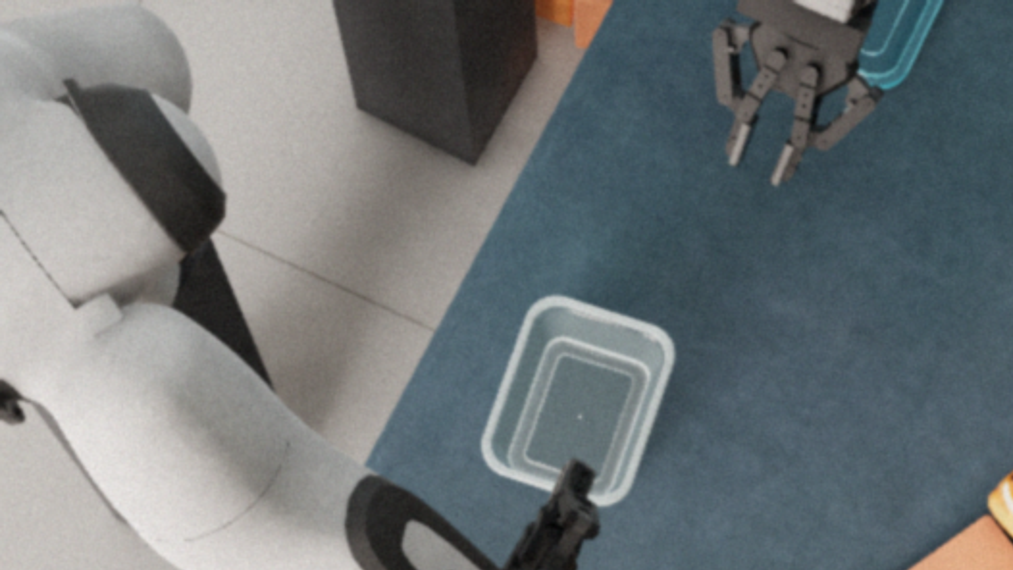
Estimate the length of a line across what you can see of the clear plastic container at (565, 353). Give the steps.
Actual size ≈ 14.4 cm
Edges: (547, 490), (608, 312)
Size in pixels = √((608 - 547)² + (490 - 312)²) = 188 px
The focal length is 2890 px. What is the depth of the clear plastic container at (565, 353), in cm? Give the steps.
Distance = focal length · actual size / size in pixels = 2890 · 14.4 / 188 = 221.4 cm
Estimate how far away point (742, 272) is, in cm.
223.4
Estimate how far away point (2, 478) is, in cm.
293.3
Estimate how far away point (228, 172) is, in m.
3.014
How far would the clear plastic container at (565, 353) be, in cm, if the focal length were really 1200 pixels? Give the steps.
Distance = focal length · actual size / size in pixels = 1200 · 14.4 / 188 = 91.9 cm
